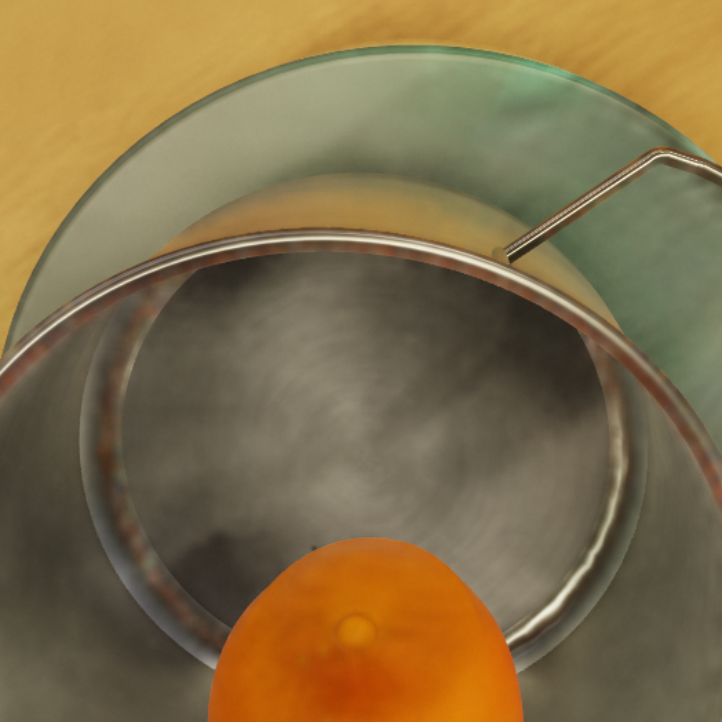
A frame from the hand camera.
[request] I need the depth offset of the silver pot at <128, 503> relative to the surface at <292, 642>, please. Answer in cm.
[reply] 7.7
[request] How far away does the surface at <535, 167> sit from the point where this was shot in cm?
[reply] 18.2
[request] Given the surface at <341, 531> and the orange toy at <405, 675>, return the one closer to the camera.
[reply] orange toy at <405, 675>
